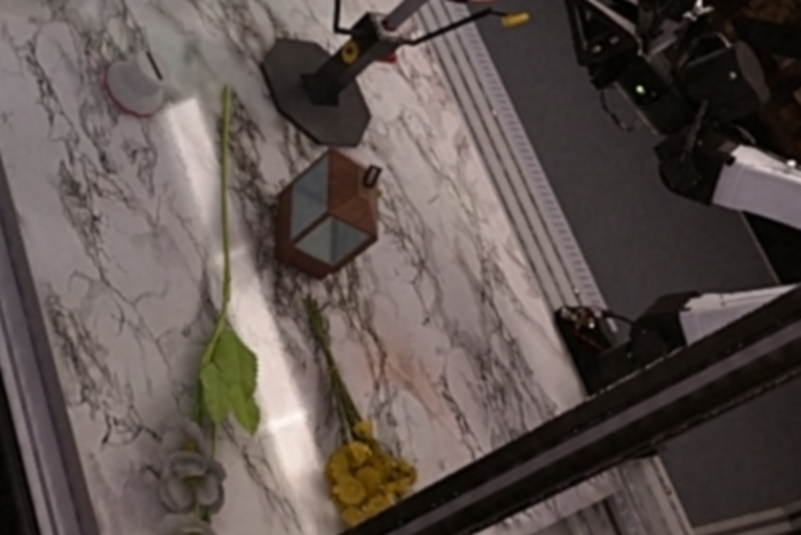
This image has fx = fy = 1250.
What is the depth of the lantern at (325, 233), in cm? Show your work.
Physical span ≈ 13.9 cm
Opposite edges: (321, 279), (334, 149)
Span in the image = √((334 − 321)² + (279 − 149)²) = 131 px
Distance = focal length × physical span ÷ span in the image = 1250 × 13.9 ÷ 131 = 132.6 cm
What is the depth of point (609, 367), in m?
1.470
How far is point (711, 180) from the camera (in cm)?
132.3
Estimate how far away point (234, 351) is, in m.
1.169
